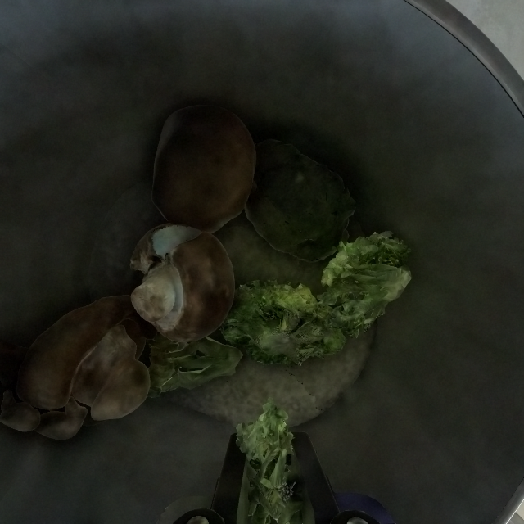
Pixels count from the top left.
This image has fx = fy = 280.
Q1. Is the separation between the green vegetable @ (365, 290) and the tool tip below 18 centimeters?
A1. yep

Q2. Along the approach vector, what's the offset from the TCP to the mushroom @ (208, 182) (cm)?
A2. 0.9 centimeters

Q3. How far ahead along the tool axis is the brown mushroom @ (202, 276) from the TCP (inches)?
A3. 0.3 inches

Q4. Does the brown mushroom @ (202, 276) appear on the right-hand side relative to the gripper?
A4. nope

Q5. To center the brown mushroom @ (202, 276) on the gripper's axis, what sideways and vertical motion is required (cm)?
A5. 2.7 centimeters to the left / 6.7 centimeters up

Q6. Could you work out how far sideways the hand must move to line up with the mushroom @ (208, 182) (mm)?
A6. 25 millimeters to the left

